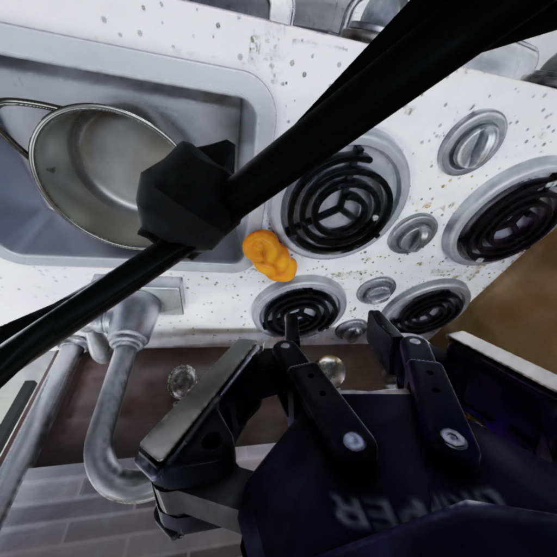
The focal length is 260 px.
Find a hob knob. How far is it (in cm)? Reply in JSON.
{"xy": [376, 294], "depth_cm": 34.7}
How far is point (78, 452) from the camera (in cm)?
29.5
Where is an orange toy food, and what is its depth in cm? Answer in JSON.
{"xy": [283, 265], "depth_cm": 27.2}
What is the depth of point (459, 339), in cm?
11.0
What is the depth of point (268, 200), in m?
0.237
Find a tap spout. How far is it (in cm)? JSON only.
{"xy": [117, 488], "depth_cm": 17.6}
